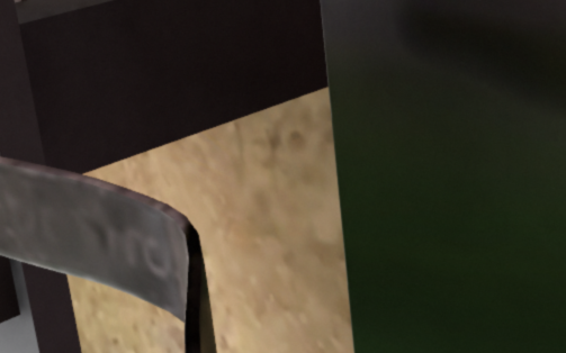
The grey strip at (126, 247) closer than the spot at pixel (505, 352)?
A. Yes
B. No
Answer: A. Yes
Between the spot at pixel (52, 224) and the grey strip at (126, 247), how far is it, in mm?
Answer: 13 millimeters
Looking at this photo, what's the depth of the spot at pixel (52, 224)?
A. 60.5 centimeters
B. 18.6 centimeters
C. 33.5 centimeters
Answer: B. 18.6 centimeters
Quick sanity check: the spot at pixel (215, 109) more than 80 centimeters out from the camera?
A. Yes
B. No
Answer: B. No
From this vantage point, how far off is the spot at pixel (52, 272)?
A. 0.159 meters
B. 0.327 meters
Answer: B. 0.327 meters
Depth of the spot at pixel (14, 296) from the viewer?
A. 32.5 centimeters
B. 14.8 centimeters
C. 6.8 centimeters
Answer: A. 32.5 centimeters
